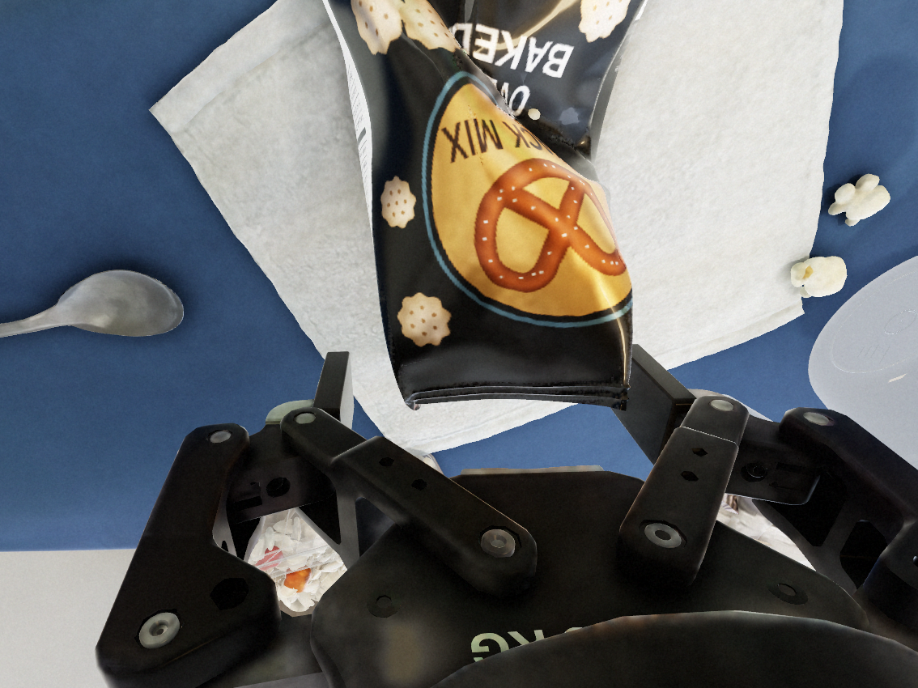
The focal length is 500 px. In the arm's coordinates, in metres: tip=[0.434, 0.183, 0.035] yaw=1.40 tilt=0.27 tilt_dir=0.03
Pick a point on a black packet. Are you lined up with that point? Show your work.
Black packet: pixel (549, 17)
Going straight down, the gripper lands at: (454, 285)
Gap right in the image: about 0.022 m
Gap up in the image: about 0.091 m
Image right, in the arm's axes = (cos(yaw), sin(yaw)) = (cos(1.40), sin(1.40)) = (0.170, 0.985)
Image up, in the arm's axes = (-sin(yaw), cos(yaw)) = (-0.985, 0.170)
Move = gap right * image right + gap up * image up = 0.022 * (0.170, 0.985) + 0.091 * (-0.985, 0.170) = (-0.086, 0.037) m
Target = tip + move = (0.434, 0.183) + (-0.086, 0.037) = (0.348, 0.220) m
Distance to move = sqrt((-0.086)^2 + 0.037^2) = 0.094 m
Lined up (within 0.02 m)? 0.094 >= 0.02, so no
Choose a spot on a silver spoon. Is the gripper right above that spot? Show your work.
Silver spoon: pixel (91, 299)
Going straight down, the gripper lands at: (454, 285)
Gap right in the image: about -0.160 m
Gap up in the image: about -0.010 m
Image right, in the arm's axes = (cos(yaw), sin(yaw)) = (cos(1.40), sin(1.40)) = (0.170, 0.985)
Image up, in the arm's axes = (-sin(yaw), cos(yaw)) = (-0.985, 0.170)
Move = gap right * image right + gap up * image up = -0.160 * (0.170, 0.985) + (-0.010) * (-0.985, 0.170) = (-0.017, -0.159) m
Target = tip + move = (0.434, 0.183) + (-0.017, -0.159) = (0.417, 0.024) m
Distance to move = sqrt((-0.017)^2 + (-0.159)^2) = 0.160 m
Lined up (within 0.02 m)? 0.160 >= 0.02, so no
